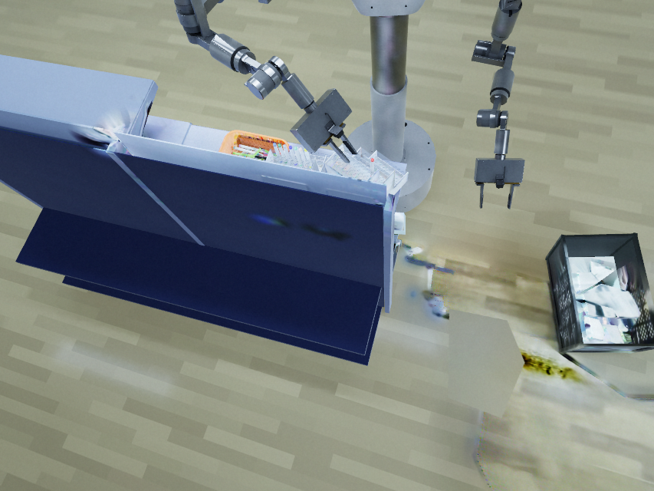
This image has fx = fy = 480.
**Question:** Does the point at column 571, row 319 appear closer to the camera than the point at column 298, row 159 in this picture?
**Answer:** nope

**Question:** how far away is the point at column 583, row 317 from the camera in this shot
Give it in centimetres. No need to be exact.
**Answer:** 226 cm

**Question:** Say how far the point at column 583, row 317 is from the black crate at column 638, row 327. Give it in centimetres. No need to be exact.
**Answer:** 25 cm

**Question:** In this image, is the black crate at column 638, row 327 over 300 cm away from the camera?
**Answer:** nope

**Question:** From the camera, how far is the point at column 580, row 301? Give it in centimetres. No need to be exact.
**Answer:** 227 cm

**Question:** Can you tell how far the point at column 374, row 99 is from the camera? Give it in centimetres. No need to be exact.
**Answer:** 206 cm

